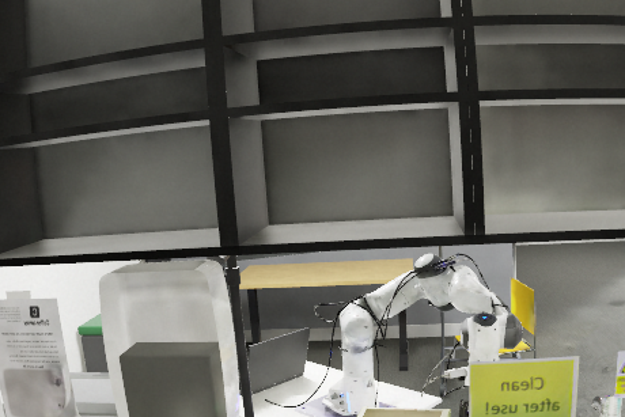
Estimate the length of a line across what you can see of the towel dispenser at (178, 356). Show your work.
Physical size ≈ 27.7 cm
Edge pixels: (107, 364), (236, 351)
Size in the image = sqrt((236 - 107)^2 + (364 - 351)^2) = 130 px
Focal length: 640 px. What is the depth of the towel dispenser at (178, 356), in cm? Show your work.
Distance = focal length * physical size / size in the image = 640 * 27.7 / 130 = 136.4 cm
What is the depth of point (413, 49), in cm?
131.4
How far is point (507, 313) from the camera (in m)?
1.825
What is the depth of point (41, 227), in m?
1.509
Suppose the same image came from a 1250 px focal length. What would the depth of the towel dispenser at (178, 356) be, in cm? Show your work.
Distance = focal length * physical size / size in the image = 1250 * 27.7 / 130 = 266.3 cm
